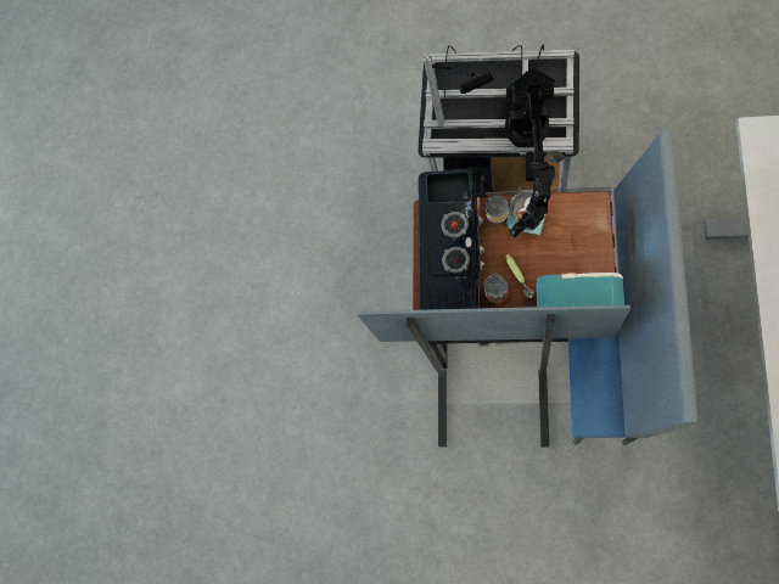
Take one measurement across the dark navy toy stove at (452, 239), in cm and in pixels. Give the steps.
Actual size ≈ 17.5 cm
Edge pixels: (418, 240), (478, 239)
Size in pixels = √((478 − 418)² + (240 − 239)²) = 60 px
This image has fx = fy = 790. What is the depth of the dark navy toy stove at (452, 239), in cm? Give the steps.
Depth = focal length × actual size ÷ size in pixels = 790 × 17.5 ÷ 60 = 230.4 cm
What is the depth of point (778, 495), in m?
2.024
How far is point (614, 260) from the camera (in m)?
2.270
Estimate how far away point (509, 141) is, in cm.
242.0
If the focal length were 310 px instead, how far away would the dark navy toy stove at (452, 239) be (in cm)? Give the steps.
Depth = focal length × actual size ÷ size in pixels = 310 × 17.5 ÷ 60 = 90.4 cm
